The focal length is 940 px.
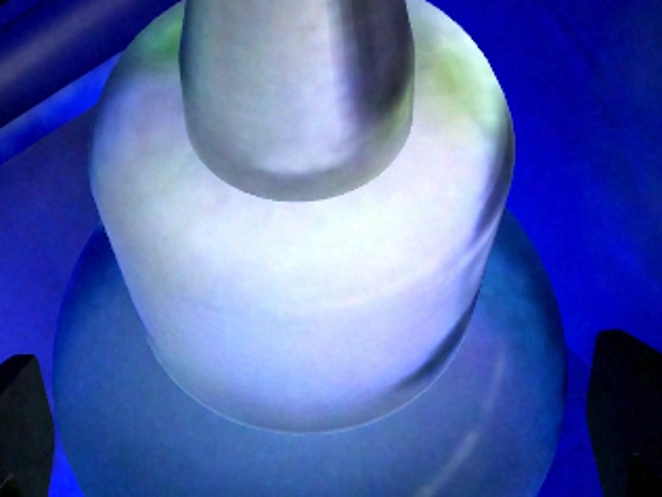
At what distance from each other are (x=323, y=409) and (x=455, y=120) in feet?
0.084

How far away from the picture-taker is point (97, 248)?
0.315ft

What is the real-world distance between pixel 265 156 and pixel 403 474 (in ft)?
0.117

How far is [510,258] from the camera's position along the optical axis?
0.094 metres

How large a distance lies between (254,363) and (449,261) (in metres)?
0.016

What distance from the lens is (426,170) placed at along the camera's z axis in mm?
65

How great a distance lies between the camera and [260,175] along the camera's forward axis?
6.2cm

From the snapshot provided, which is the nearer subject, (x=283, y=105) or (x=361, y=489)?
(x=283, y=105)

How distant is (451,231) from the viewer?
64 millimetres

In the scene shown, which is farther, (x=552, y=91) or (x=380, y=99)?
(x=552, y=91)

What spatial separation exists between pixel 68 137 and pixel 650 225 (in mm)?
82

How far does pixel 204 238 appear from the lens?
0.205 ft

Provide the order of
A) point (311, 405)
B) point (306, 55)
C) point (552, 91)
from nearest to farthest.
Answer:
point (306, 55) → point (311, 405) → point (552, 91)

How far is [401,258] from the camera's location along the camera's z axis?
2.46 inches

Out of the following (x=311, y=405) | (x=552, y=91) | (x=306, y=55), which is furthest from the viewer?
(x=552, y=91)

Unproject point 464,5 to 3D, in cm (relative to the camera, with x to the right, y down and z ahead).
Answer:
(1.8, -3.2, 12.5)

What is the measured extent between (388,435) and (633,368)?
3.3cm

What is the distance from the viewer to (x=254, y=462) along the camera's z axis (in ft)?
0.269

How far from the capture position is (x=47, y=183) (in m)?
0.143

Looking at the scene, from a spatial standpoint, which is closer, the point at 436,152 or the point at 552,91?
the point at 436,152

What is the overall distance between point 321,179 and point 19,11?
0.030 metres

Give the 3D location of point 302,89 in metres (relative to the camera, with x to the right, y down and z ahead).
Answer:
(-0.002, -0.009, 0.056)

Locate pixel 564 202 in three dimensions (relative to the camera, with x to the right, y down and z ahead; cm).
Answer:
(3.5, -0.7, 14.2)
